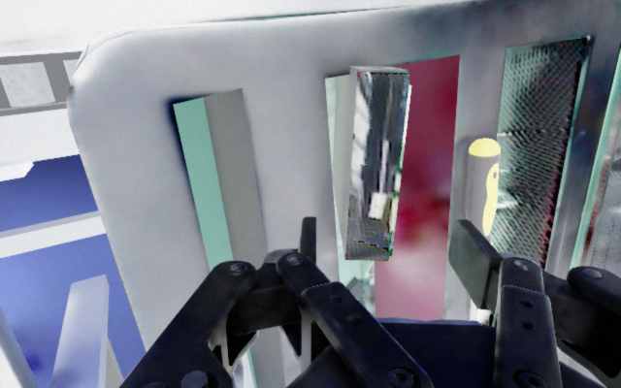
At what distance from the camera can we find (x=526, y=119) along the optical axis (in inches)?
13.50

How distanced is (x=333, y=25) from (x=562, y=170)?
10.25 inches

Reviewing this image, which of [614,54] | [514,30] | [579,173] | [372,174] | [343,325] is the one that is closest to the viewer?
[343,325]

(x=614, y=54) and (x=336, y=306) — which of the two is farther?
(x=614, y=54)

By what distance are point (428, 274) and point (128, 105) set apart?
0.263m

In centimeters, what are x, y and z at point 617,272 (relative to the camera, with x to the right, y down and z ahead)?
(31.8, 8.1, 38.1)

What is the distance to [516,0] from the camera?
0.240 meters

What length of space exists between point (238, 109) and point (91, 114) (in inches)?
2.59

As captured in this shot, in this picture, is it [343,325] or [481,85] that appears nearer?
[343,325]

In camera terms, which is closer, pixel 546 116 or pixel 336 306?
pixel 336 306

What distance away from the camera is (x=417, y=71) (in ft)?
0.886

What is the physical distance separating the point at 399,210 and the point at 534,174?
0.138 m

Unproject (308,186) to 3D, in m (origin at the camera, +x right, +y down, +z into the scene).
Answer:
(-0.001, -0.004, 0.209)

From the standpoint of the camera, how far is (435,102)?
0.263 m

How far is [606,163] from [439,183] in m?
0.206

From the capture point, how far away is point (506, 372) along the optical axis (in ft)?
0.241

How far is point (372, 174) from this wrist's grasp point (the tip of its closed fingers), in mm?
31

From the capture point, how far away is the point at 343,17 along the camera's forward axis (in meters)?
0.190

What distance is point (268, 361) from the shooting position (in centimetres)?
28.9

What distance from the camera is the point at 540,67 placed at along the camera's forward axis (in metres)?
0.319

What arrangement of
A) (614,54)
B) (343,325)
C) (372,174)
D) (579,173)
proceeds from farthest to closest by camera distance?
1. (579,173)
2. (614,54)
3. (372,174)
4. (343,325)

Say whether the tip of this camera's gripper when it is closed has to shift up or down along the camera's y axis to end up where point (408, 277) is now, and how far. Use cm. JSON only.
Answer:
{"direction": "down", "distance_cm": 6.1}

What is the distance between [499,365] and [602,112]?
348 mm

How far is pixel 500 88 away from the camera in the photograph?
0.842ft

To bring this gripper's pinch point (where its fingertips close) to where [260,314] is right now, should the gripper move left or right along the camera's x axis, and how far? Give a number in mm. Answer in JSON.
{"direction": "left", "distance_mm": 49}

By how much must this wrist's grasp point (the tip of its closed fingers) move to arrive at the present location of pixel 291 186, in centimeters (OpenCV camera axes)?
(-4.4, -2.2, 3.2)

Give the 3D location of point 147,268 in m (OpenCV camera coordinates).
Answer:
(-0.082, 0.037, 0.186)
